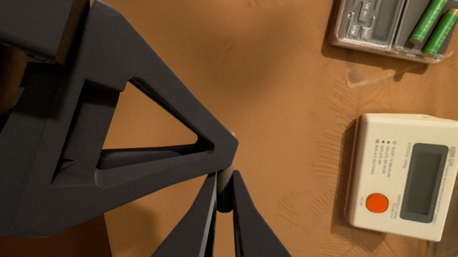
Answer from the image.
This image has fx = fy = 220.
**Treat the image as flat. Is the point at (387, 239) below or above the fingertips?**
Below

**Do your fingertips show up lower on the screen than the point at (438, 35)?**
Yep

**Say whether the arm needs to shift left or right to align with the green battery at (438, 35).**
Right

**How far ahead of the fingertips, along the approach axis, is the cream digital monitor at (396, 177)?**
Roughly 6.5 cm

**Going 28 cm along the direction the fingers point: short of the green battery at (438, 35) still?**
Nope

